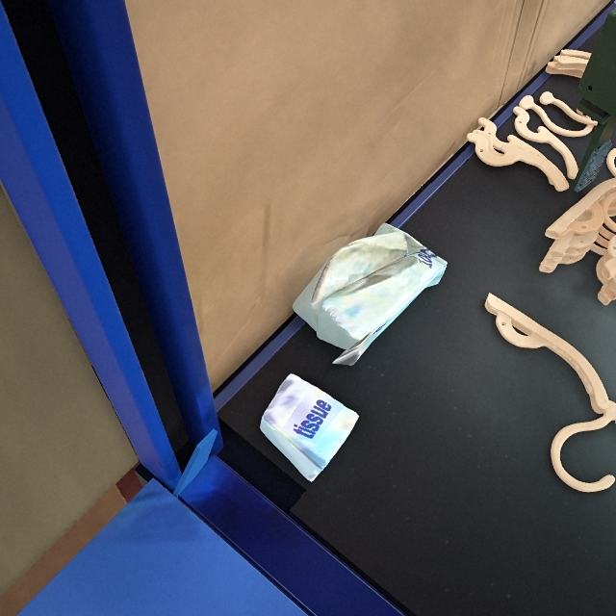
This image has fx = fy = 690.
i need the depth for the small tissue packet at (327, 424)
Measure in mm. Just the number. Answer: 502
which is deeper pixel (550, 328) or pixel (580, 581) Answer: pixel (550, 328)
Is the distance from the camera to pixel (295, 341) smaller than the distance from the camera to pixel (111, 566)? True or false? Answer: false
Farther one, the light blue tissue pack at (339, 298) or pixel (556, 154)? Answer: pixel (556, 154)
